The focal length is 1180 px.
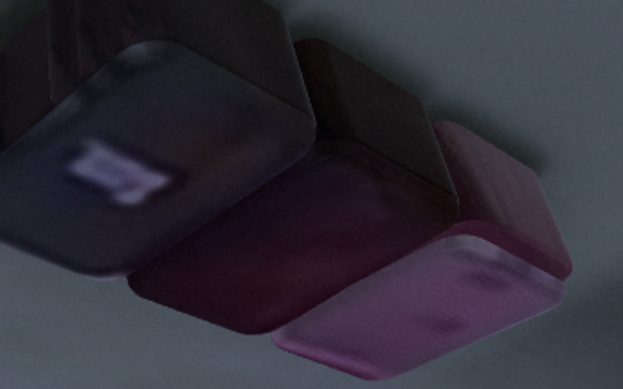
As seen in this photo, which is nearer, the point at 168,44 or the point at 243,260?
the point at 168,44

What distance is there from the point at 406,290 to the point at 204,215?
3.4cm

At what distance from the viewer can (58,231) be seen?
0.144 metres

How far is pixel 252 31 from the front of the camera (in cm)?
13.7

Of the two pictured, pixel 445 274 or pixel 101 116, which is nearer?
pixel 101 116

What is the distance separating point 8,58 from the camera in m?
0.141

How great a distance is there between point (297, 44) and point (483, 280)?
0.042 m

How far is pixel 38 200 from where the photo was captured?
0.138 meters

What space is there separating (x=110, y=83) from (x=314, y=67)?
33 mm

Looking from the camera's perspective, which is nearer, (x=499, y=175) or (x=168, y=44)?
(x=168, y=44)

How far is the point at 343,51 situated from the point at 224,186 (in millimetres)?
26

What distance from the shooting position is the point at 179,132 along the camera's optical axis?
13.2 centimetres

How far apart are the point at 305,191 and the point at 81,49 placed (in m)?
0.035

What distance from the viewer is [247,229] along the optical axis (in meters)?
0.151

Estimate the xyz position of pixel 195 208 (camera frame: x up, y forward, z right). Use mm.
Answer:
(-2, 145, -14)

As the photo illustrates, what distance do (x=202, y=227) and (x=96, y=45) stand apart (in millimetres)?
33

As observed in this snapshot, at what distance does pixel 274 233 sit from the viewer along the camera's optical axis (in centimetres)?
15.2

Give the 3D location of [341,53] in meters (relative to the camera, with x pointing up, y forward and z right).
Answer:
(0.018, 0.154, 0.004)

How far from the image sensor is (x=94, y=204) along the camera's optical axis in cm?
14.1

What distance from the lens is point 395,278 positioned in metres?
0.162

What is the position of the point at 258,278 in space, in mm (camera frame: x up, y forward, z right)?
(-11, 161, -7)
